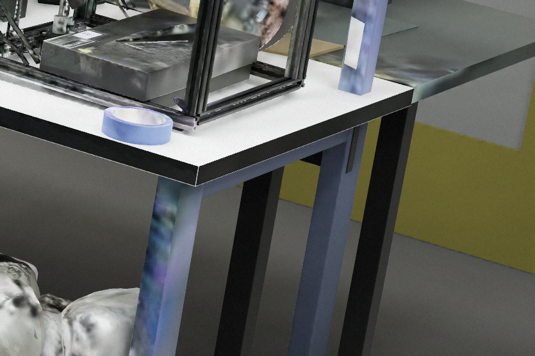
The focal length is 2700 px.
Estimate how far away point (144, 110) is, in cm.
392.3
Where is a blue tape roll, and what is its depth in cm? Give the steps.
Pixel: (146, 122)
Opposite edges: (102, 120), (171, 130)
Apparent size = sqrt((171 - 102)^2 + (130 - 120)^2) = 70 px
Physical size: about 10.0 cm
Distance = focal length * physical size / apparent size = 2700 * 10.0 / 70 = 385.7 cm
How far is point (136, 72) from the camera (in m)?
3.956
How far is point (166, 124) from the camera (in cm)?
386.7
